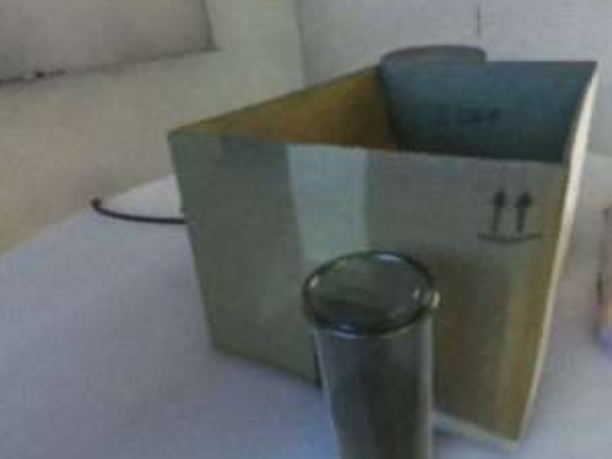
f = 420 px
Give me the range from the camera to the transparent cup at column 390, row 400. I need it in cm. No need to be exact. 27 centimetres
In terms of distance to the camera, which is greater: the spot at column 455, row 376 or the spot at column 449, row 196? the spot at column 455, row 376
How much distance separates the camera from the spot at column 145, row 198 (cm)? No need to be exact. 109 centimetres
Which is nearer to us in this shot, the spot at column 455, row 233 or the spot at column 233, row 235? the spot at column 455, row 233
How far is the spot at column 64, row 415 from me, looking through this camera (cm)? No need to be exact. 49 centimetres
Measure the spot at column 233, row 235 to the transparent cup at column 390, row 400, straight line. I need it in cm. No need to be exact. 24 centimetres
What depth would a depth sensor at the camera report for the spot at column 119, row 439 (cm)? No need to be exact. 44 centimetres
